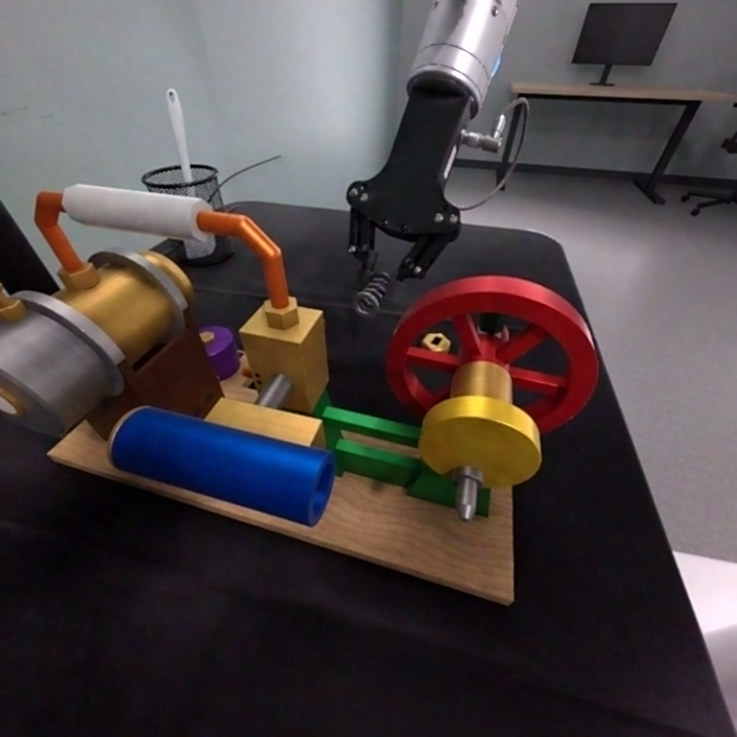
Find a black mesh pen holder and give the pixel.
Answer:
(157,172)

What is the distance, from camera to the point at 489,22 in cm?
22.3

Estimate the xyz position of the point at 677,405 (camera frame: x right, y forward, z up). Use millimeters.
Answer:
(1150, 1283, -137)

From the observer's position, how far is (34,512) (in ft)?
0.73

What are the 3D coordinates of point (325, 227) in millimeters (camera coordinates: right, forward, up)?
(-71, 572, 233)

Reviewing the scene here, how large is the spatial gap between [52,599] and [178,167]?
471 millimetres

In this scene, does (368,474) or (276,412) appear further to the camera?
(368,474)

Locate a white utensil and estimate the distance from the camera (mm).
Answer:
[186, 173], 444 mm

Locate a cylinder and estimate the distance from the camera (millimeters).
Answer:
[279, 482], 120 millimeters

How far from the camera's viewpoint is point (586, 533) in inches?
8.60

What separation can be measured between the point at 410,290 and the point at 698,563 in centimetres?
73.8

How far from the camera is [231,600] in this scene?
19.0 cm

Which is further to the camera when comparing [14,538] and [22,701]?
[14,538]

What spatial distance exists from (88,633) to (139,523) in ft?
0.18

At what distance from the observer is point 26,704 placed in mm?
159

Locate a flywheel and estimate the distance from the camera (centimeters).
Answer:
(581, 386), 16.1 centimeters

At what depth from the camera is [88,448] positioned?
24.4 cm

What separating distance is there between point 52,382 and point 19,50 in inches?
30.96

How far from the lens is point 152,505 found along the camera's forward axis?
228 millimetres

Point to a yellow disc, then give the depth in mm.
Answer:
[479, 456], 142 mm

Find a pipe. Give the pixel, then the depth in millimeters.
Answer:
[184, 222], 130 millimeters

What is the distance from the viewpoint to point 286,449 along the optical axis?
0.13m

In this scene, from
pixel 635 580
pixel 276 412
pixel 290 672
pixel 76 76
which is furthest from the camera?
pixel 76 76
